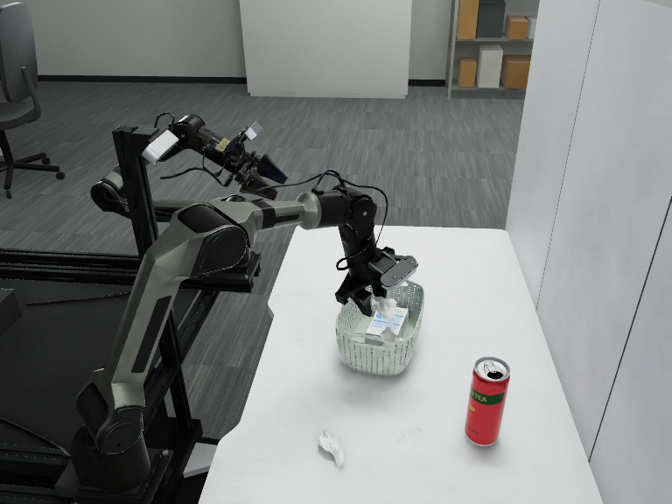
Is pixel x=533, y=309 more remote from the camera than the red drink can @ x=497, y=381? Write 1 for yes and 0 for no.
1
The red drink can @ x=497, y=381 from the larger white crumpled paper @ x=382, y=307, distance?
10.2 in
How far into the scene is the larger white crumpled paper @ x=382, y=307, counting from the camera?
40.8 in
